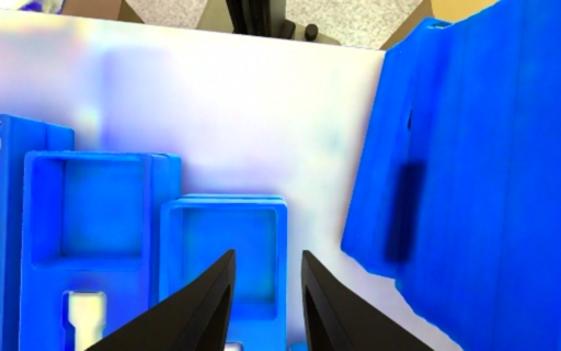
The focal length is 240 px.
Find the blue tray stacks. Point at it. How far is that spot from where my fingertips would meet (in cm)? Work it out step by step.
Where the fingertips would meet: at (268, 260), depth ≈ 11.1 cm
Blue tray stacks: at (384, 133), depth ≈ 16.5 cm
Ahead = object depth - fingertip depth = 16.5 - 11.1 = 5.4 cm
Right of the fingertips ≈ 7.6 cm
Down from the fingertips ≈ -6.8 cm
Distance = √(ahead² + right² + down²) = √(5.4² + 7.6² + (-6.8)²) = 11.5 cm
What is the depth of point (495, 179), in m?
0.10
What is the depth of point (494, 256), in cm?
10.0
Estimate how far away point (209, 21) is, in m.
0.75
